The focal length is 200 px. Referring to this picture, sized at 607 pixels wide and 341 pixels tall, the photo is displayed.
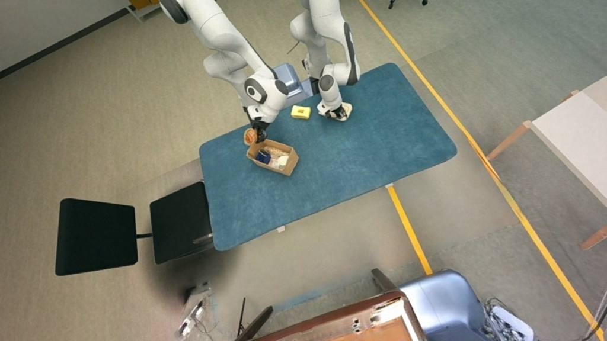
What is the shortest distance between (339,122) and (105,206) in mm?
1638

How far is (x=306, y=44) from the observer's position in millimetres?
1099

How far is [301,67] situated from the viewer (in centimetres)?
235.8

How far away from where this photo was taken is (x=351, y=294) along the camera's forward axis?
1578 mm

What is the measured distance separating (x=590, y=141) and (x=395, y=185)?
1112 millimetres

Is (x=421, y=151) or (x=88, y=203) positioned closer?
(x=421, y=151)

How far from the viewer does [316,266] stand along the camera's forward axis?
168.6 cm

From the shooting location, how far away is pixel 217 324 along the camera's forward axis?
1.698m

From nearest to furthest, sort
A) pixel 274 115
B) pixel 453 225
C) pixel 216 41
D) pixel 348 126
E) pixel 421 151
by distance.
pixel 216 41 → pixel 274 115 → pixel 421 151 → pixel 348 126 → pixel 453 225

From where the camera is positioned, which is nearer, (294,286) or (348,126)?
(348,126)

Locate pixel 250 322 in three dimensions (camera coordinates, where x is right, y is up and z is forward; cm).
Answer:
(-44.3, -126.9, 165.5)

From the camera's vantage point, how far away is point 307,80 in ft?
6.231

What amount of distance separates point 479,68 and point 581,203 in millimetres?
1367

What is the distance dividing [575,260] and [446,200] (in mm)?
851

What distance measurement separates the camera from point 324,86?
34.77 inches

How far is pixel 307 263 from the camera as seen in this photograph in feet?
5.597

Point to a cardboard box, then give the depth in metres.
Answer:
(252, 150), 1.126 metres

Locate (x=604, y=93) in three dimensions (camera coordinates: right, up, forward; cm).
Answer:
(182.9, 46.6, 120.3)
